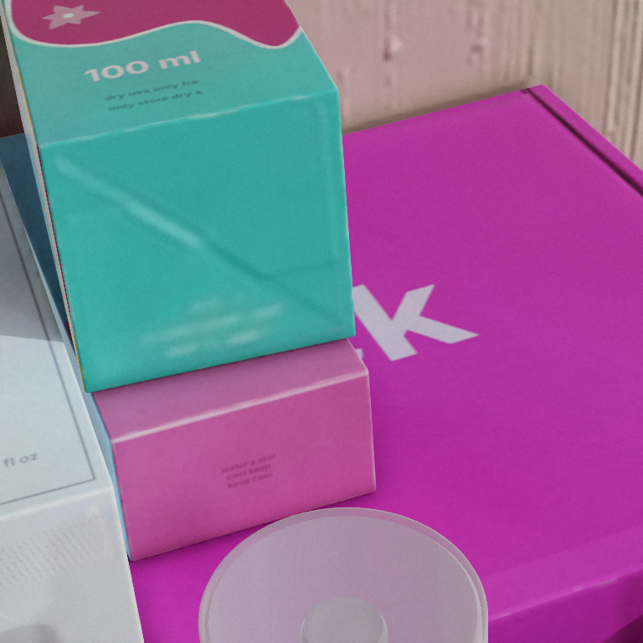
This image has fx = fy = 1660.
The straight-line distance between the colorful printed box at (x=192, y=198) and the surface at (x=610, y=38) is 260 millimetres.
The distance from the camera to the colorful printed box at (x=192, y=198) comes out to 354 millimetres.
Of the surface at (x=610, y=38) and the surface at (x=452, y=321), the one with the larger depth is the surface at (x=610, y=38).
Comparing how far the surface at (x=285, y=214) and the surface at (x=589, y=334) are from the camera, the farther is the surface at (x=589, y=334).
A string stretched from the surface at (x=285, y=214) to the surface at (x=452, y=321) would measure 102 millimetres.
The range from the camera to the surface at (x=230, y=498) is 382 millimetres.
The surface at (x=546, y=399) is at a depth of 421 millimetres.
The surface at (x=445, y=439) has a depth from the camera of 411 millimetres.
